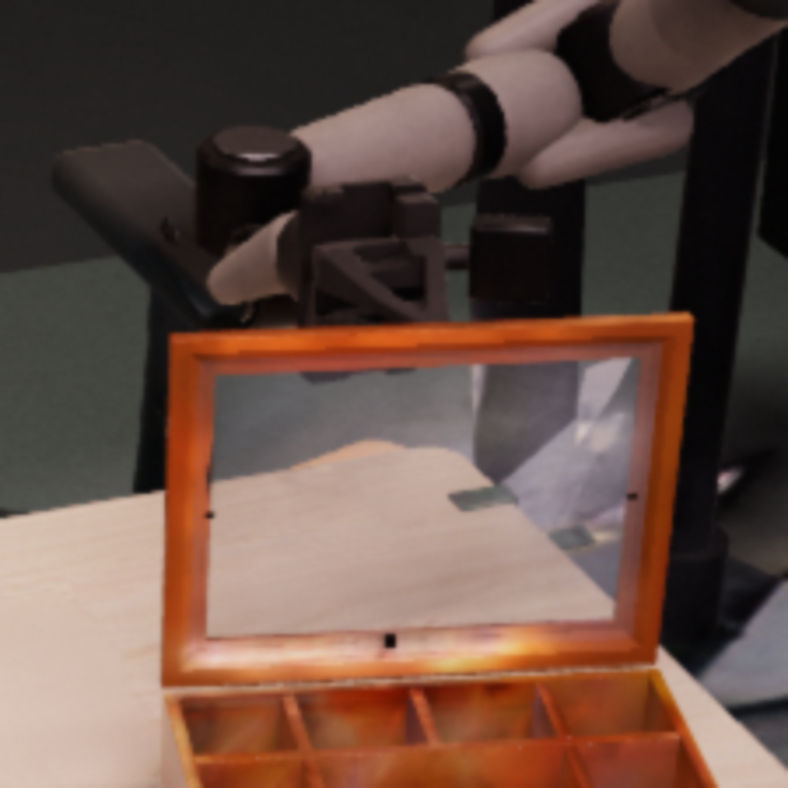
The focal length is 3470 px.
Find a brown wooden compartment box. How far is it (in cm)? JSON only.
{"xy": [520, 467], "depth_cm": 173.3}
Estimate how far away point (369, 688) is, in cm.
177.2
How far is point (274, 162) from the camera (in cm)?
189.2
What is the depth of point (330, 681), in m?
1.776
